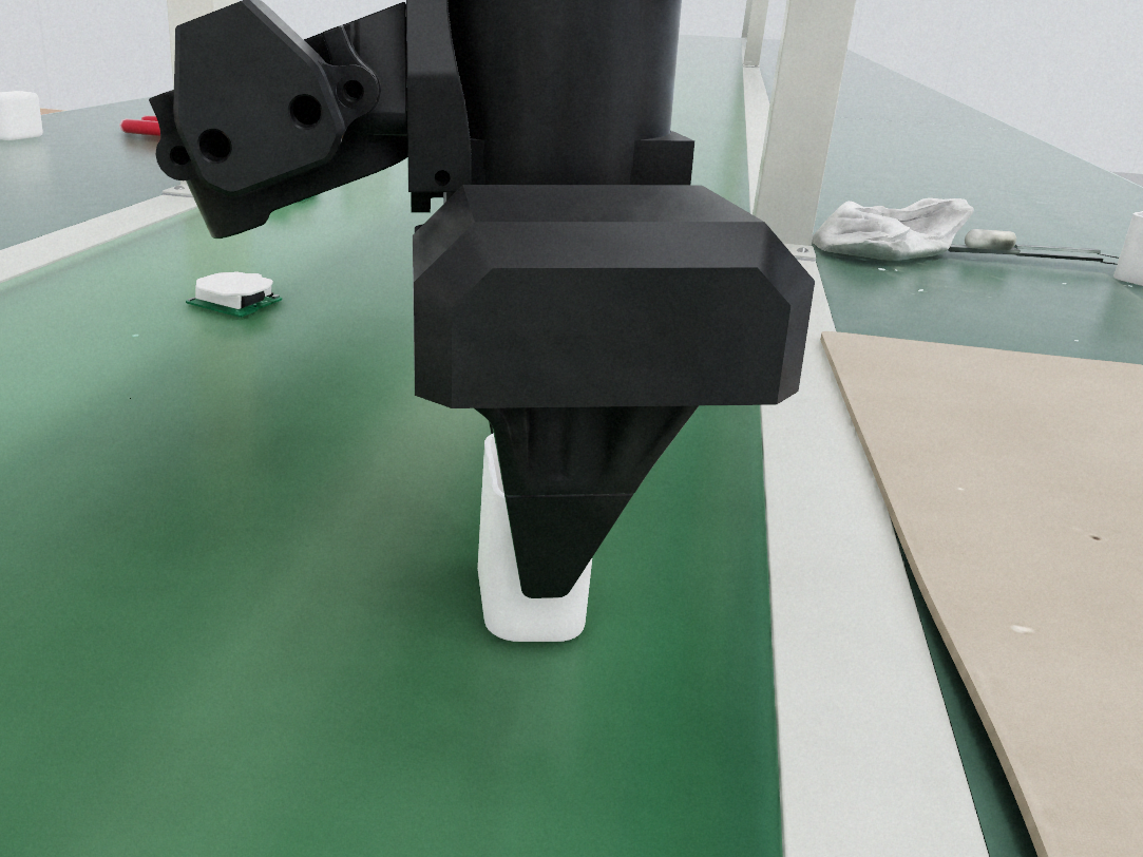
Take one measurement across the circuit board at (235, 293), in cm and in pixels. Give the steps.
Actual span ~ 4.4 cm
Endpoints: (195, 291), (281, 297)
Span in the image = sqrt((281 - 195)**2 + (297 - 291)**2) = 86 px
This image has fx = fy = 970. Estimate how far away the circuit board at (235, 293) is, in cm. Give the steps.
Depth = focal length * actual span / span in the image = 970 * 4.4 / 86 = 49.6 cm
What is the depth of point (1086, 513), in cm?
32.2
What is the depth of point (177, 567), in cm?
28.0
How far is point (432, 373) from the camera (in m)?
0.148
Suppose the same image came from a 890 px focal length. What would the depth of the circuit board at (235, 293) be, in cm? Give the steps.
Depth = focal length * actual span / span in the image = 890 * 4.4 / 86 = 45.5 cm
